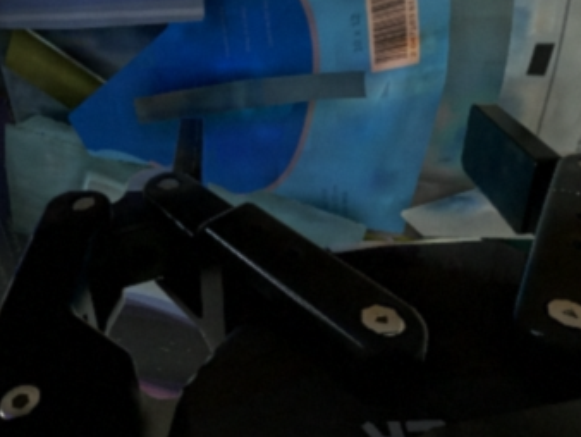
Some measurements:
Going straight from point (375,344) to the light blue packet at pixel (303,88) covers 11.1 centimetres.
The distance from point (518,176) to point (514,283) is 5.3 centimetres.
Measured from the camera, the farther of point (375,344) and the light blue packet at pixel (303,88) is the light blue packet at pixel (303,88).
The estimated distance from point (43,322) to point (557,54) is 15.6 centimetres.
